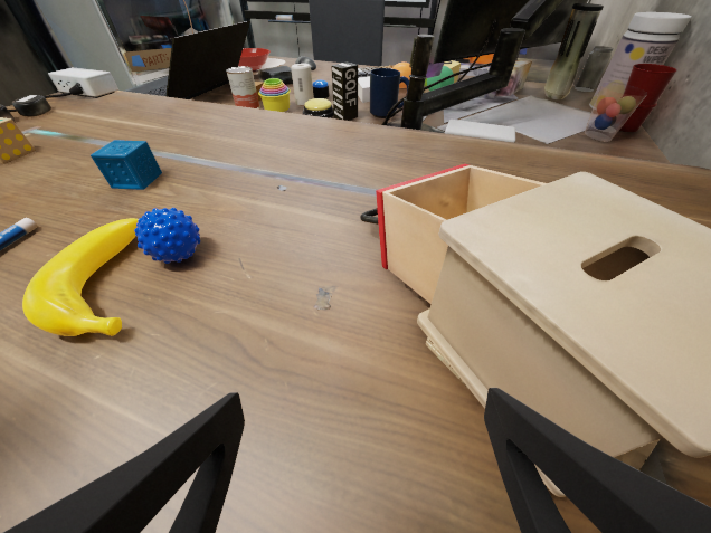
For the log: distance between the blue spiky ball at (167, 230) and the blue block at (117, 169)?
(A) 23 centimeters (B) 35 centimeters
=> A
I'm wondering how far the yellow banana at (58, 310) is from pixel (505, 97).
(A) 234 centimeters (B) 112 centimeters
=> B
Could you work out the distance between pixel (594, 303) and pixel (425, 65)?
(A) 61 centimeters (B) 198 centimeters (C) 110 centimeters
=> A
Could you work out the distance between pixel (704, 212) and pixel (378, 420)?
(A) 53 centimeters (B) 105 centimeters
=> A
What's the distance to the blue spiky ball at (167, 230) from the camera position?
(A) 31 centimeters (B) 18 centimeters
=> A
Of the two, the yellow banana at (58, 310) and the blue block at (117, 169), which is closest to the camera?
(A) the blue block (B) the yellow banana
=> B
